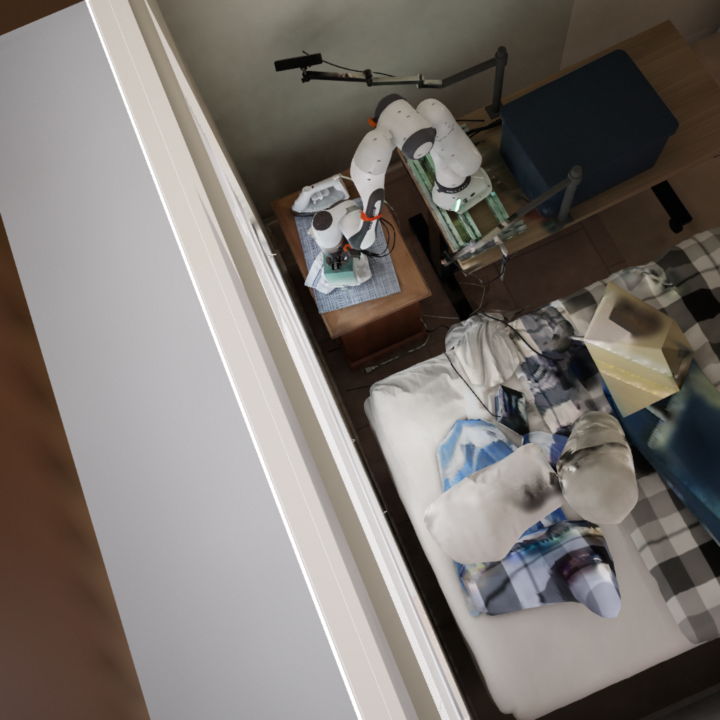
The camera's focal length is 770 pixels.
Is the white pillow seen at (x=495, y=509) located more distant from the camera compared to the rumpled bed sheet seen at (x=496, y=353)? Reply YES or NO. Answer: NO.
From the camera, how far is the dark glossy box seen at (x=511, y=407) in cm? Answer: 273
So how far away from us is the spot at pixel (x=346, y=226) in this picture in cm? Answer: 256
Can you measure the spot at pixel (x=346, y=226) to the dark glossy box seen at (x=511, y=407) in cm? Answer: 86
